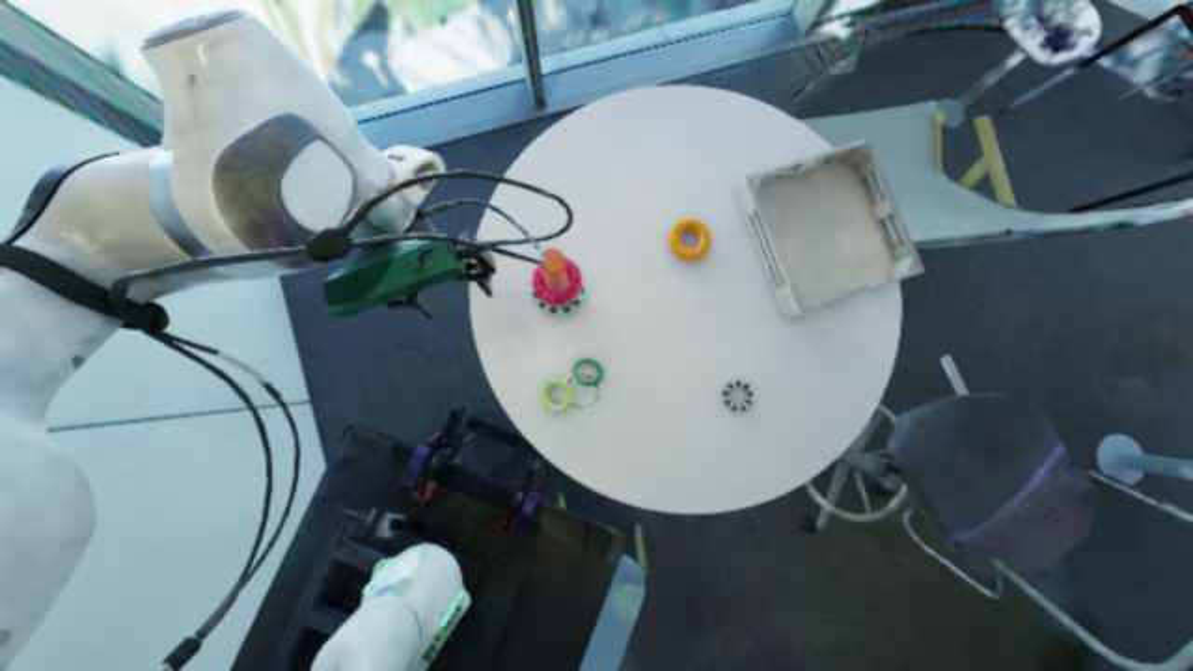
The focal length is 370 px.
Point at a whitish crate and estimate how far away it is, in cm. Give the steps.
Pixel: (798, 219)
Opposite edges: (805, 158), (852, 296)
Span in the image = √((852 − 805)² + (296 − 158)²) = 146 px
True span ≈ 29.7 cm
Depth = focal length × true span / span in the image = 370 × 29.7 / 146 = 75.3 cm
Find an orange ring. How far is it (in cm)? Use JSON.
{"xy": [677, 245], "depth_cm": 75.5}
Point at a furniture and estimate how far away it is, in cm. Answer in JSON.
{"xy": [897, 129], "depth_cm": 158.2}
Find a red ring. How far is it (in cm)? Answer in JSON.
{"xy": [573, 276], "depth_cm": 68.1}
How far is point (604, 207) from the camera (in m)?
0.78
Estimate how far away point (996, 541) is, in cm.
105.0
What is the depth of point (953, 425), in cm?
107.8
